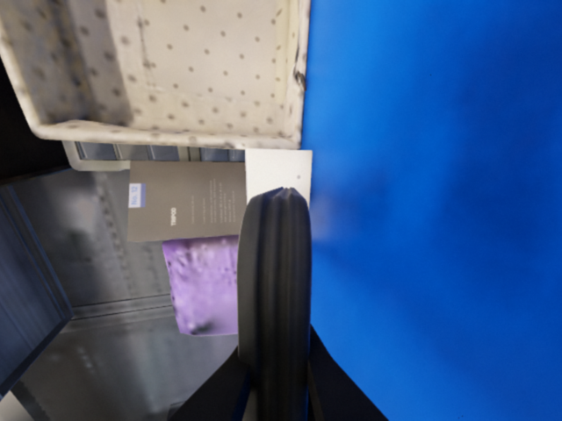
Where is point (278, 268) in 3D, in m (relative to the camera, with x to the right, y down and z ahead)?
(-0.001, 0.017, 0.057)

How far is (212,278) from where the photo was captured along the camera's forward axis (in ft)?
1.253

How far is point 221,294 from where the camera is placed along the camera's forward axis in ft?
1.304

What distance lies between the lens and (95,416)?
2.840 ft

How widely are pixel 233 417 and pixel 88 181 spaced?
711 millimetres

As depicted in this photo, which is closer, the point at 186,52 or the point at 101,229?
the point at 186,52

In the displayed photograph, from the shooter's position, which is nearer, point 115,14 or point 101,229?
point 115,14

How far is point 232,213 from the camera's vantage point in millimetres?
358

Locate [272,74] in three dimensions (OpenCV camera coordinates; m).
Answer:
(-0.014, -0.234, 0.339)

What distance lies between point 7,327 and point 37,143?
0.481m

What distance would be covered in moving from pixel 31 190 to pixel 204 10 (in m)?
0.613

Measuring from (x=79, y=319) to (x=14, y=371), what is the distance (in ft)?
0.533

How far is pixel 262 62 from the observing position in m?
0.330

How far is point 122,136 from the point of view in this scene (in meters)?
0.270

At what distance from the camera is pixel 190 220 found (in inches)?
13.53

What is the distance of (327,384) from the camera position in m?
0.050

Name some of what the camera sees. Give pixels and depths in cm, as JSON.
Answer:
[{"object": "grey box", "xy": [212, 191], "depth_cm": 35.8}, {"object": "dark grey case", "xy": [279, 218], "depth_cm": 6.2}]

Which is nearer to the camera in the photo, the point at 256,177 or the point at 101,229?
the point at 256,177
